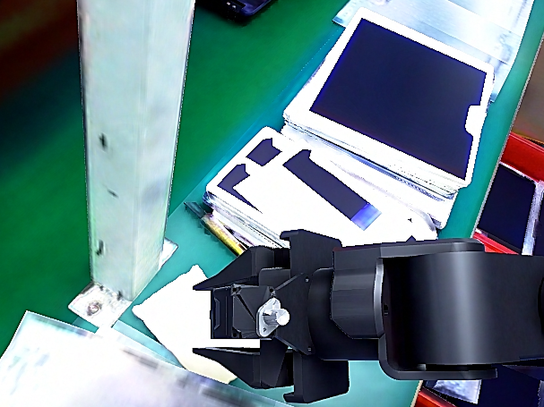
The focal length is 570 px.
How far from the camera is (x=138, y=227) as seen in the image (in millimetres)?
434

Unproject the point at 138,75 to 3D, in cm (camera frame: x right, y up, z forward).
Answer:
(-7.5, 7.2, 32.3)

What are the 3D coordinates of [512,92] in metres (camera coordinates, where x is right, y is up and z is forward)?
(0.376, 0.174, 0.884)

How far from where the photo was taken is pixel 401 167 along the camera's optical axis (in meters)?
0.639

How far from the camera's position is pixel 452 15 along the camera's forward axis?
3.207 feet

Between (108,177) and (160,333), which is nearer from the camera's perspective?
(108,177)

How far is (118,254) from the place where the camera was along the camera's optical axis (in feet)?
1.541

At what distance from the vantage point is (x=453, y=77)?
762 millimetres

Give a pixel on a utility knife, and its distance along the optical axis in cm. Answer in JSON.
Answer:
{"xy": [218, 229], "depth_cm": 58.2}

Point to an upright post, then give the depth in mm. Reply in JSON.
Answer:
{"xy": [145, 36], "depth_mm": 302}

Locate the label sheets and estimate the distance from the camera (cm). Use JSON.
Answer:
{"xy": [241, 168], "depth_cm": 60.4}

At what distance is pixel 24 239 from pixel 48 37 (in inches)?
12.14

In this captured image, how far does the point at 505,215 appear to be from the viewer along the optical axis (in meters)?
1.516

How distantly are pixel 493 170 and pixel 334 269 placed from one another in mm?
509

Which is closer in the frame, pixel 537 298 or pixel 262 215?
pixel 537 298

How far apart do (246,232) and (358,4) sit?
1.706ft

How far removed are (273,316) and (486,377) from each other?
12.0cm

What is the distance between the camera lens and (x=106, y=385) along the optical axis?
1.420 feet

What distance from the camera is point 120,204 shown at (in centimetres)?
41.9

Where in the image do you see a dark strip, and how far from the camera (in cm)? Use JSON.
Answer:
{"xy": [356, 202], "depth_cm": 60.5}
